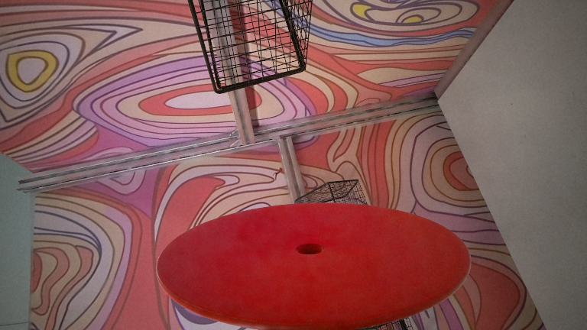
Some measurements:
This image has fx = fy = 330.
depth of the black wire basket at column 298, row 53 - 323mm
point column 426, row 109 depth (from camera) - 823mm
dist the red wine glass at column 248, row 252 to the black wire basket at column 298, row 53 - 273mm
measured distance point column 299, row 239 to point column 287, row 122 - 689mm
